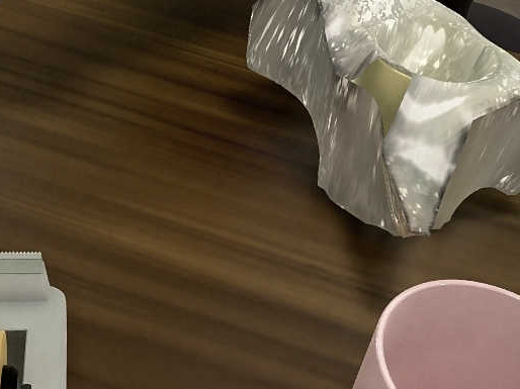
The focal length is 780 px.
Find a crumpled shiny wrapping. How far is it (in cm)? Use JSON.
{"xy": [392, 155], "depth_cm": 39.6}
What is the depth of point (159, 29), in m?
0.605
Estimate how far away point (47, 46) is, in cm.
55.6
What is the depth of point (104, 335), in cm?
35.8
